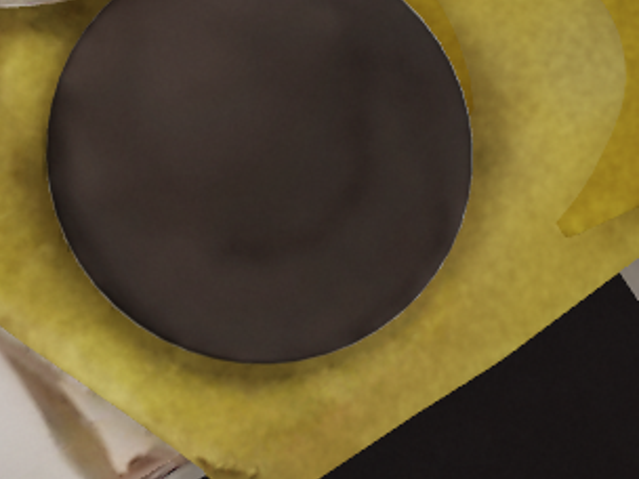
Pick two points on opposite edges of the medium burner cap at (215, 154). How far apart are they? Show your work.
Physical span ≈ 7.6 cm
Edge pixels: (46, 154), (472, 154)
Apparent span = 472 − 46 = 426 px
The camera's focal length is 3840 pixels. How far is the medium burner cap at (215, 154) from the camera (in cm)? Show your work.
Depth = focal length × physical span / apparent span = 3840 × 7.6 / 426 = 68.5 cm
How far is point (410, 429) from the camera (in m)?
1.53
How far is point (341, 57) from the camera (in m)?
0.68
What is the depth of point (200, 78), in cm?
68.2
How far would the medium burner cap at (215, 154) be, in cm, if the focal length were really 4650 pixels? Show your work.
Depth = focal length × physical span / apparent span = 4650 × 7.6 / 426 = 83.0 cm
